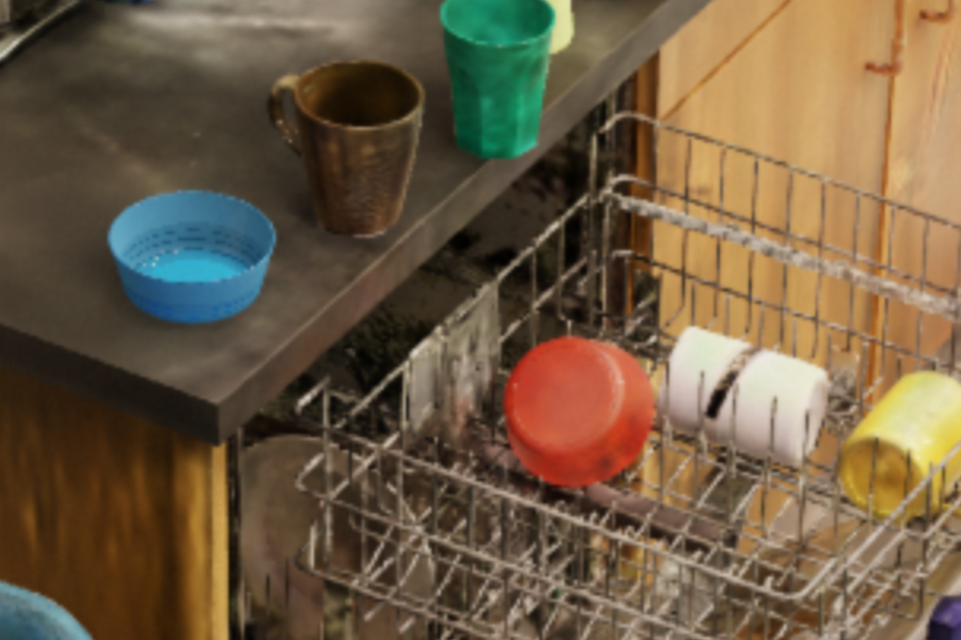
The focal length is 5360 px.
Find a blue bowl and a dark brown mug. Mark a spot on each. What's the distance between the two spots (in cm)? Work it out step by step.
Blue bowl: at (217, 251), depth: about 397.2 cm
Dark brown mug: at (353, 160), depth: about 395.4 cm
Offset in the image plane: about 12.3 cm
Depth offset = 397.2 - 395.4 = 1.8 cm
Distance = sqrt(offset in the image plane^2 + depth offset^2) = sqrt(12.3^2 + 1.8^2) = 12.4 cm
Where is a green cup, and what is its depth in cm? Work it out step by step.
Position in the image: (499, 80)
Edge pixels: (447, 71), (548, 71)
Size in the image = 548 - 447 = 101 px
True size: about 7.6 cm
Distance = focal length * true size / size in the image = 5360 * 7.6 / 101 = 403.3 cm
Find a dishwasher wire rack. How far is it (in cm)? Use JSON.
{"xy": [464, 343], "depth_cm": 423.8}
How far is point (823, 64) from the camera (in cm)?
473.2
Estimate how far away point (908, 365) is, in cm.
518.2
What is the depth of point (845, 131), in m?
4.834
